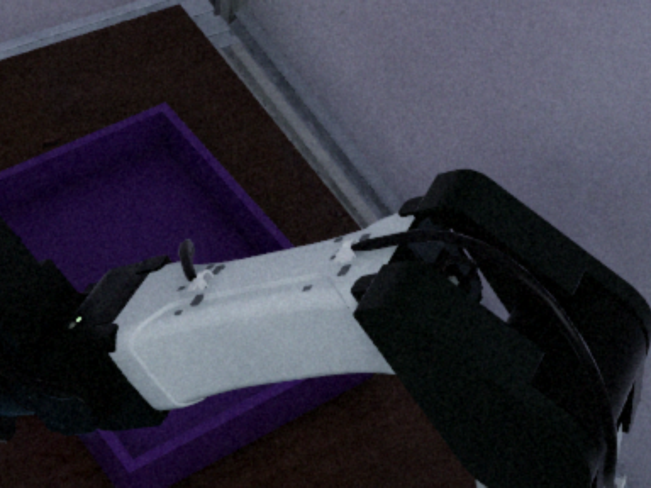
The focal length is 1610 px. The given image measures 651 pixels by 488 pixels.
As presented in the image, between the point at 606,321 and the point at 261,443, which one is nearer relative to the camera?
the point at 606,321

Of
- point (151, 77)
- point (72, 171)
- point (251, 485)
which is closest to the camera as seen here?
point (251, 485)

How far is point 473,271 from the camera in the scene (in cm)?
68.9

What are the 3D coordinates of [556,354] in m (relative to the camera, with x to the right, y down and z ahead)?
(0.098, 0.047, 0.680)

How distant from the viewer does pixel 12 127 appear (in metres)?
1.324

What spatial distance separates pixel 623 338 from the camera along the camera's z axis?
0.699 metres

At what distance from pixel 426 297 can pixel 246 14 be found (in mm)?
875

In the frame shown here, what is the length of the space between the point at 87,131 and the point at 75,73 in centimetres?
7.1

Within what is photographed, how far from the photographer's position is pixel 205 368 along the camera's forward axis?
2.556 ft

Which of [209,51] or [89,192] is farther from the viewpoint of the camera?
[209,51]

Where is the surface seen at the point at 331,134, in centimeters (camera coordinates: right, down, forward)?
(0.5, -9.5, 139.8)

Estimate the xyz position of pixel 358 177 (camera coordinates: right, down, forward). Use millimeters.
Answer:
(28, -57, 1380)

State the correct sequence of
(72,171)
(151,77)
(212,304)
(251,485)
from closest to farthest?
(212,304), (251,485), (72,171), (151,77)

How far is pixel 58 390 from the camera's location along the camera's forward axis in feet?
2.648

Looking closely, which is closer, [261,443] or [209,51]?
[261,443]

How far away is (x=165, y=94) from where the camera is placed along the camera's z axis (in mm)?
1365

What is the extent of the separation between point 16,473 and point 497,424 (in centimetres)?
52.5

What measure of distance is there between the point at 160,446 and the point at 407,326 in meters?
0.459

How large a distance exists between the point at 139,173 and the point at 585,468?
2.283 ft

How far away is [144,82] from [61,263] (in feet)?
0.712

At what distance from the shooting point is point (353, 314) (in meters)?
0.665

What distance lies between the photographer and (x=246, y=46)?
1466 mm

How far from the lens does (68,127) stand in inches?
52.34
